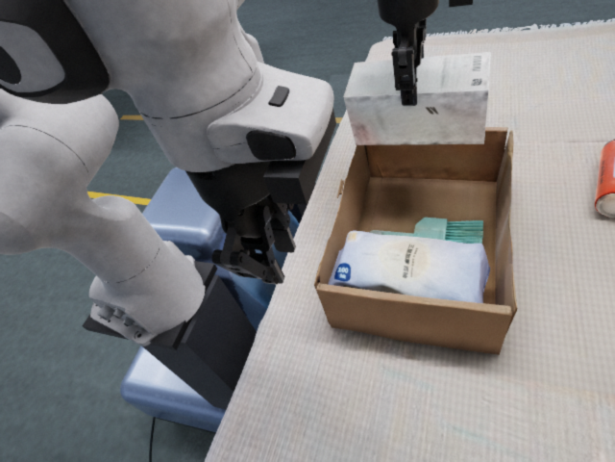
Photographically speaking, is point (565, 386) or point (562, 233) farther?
point (562, 233)

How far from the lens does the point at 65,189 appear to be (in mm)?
478

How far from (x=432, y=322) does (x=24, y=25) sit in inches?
20.40

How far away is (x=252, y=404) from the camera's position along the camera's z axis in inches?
23.87

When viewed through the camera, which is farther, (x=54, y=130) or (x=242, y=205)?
(x=54, y=130)

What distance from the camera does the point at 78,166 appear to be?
1.628ft

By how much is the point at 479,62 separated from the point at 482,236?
0.277m

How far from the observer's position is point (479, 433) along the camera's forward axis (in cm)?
51.9

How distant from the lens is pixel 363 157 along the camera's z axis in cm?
80.4

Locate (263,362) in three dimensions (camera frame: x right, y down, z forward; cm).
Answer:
(-6.9, 20.7, 64.6)

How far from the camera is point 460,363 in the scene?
1.900 ft

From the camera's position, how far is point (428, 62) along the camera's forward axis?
611 mm

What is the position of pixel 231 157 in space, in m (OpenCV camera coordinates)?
(-0.051, -0.050, 0.276)

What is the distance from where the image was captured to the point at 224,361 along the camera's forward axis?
830 millimetres

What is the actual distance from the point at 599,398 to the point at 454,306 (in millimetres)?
217

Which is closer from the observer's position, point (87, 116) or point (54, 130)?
point (54, 130)

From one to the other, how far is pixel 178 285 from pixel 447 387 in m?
0.446
